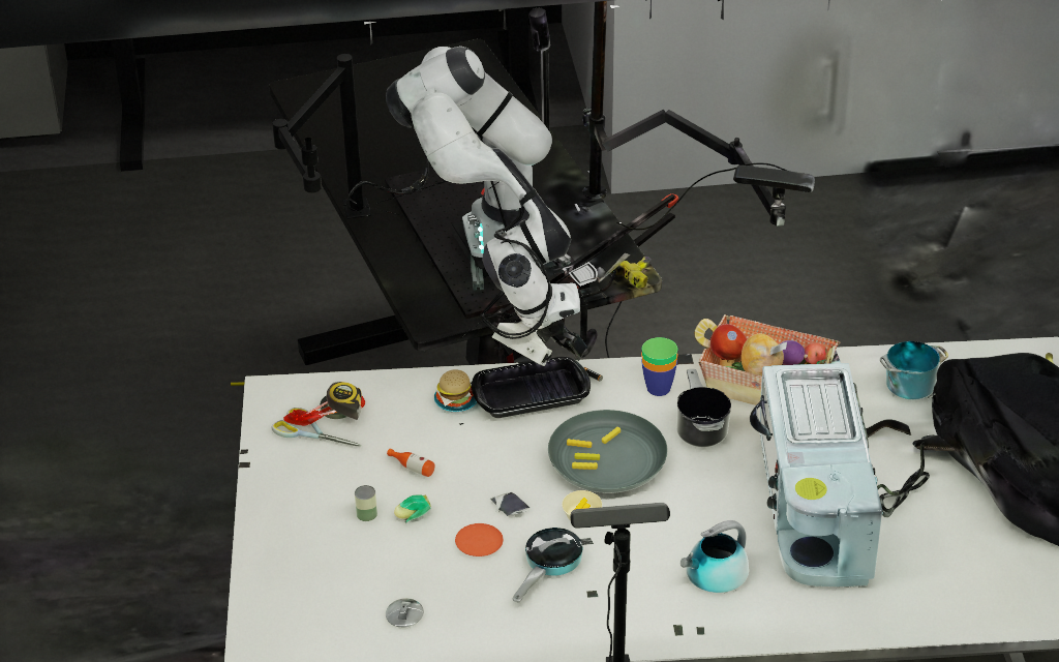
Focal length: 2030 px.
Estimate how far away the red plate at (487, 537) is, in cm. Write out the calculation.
Real span ≈ 9.8 cm
Edges: (455, 539), (503, 539)
Span in the image = 503 - 455 = 48 px
Distance = focal length · real span / span in the image = 2030 · 9.8 / 48 = 414.5 cm
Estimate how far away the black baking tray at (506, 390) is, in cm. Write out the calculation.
Real span ≈ 26.0 cm
Edges: (473, 397), (589, 376)
Span in the image = √((589 - 473)² + (397 - 376)²) = 118 px
Distance = focal length · real span / span in the image = 2030 · 26.0 / 118 = 447.3 cm
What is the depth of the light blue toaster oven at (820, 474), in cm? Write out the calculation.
Real span ≈ 20.8 cm
Edges: (768, 485), (871, 464)
Span in the image = √((871 - 768)² + (485 - 464)²) = 105 px
Distance = focal length · real span / span in the image = 2030 · 20.8 / 105 = 402.1 cm
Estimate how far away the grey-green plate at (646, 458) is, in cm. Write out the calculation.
Real span ≈ 24.9 cm
Edges: (548, 451), (667, 451)
Span in the image = 667 - 548 = 119 px
Distance = focal length · real span / span in the image = 2030 · 24.9 / 119 = 424.8 cm
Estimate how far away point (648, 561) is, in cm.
404.2
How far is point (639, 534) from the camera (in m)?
4.102
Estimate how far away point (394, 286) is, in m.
4.701
